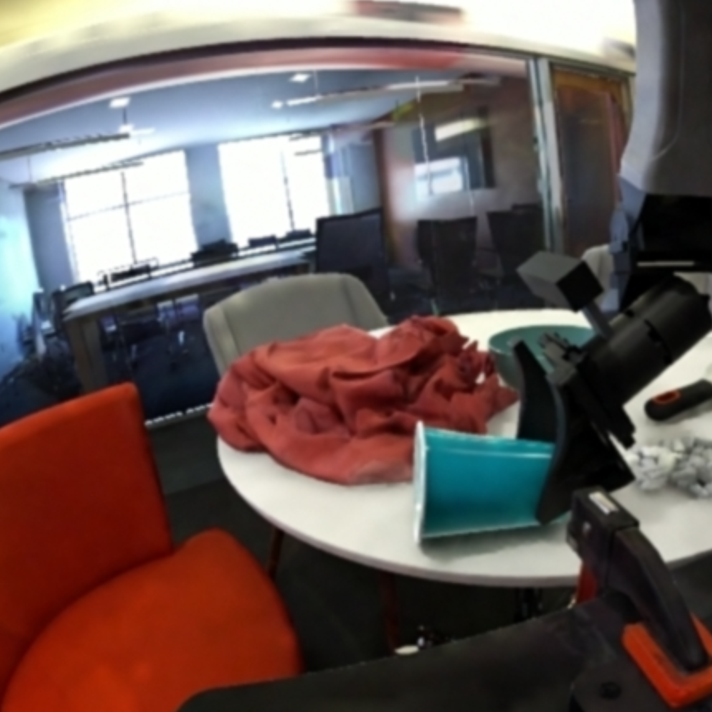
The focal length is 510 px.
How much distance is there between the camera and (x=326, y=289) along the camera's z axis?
1533mm

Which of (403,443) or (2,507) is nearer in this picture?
(403,443)

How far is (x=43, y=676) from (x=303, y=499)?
2.046 feet

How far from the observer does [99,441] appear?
2.932ft

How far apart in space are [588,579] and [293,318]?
1.304 meters

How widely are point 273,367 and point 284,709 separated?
49.9 centimetres

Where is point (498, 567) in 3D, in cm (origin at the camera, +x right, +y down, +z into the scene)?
(10.3, 15.4, 34.2)

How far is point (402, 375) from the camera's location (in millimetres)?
547

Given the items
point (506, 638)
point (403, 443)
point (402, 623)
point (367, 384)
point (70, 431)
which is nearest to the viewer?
point (506, 638)

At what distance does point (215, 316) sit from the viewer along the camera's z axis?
1.297 metres

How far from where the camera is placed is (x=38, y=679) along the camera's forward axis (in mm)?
617

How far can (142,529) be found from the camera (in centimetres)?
92.7

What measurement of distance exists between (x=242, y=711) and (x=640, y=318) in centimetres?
35.2

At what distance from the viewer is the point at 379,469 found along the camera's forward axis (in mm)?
479

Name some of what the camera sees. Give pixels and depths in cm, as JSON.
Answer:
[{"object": "blue plastic cup", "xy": [466, 499], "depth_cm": 34.8}, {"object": "red towel", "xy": [311, 400], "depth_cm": 59.8}]

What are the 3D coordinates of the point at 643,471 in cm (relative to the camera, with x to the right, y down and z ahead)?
(26.4, 10.2, 41.1)

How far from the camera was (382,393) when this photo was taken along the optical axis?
529 millimetres

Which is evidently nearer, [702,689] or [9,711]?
[702,689]
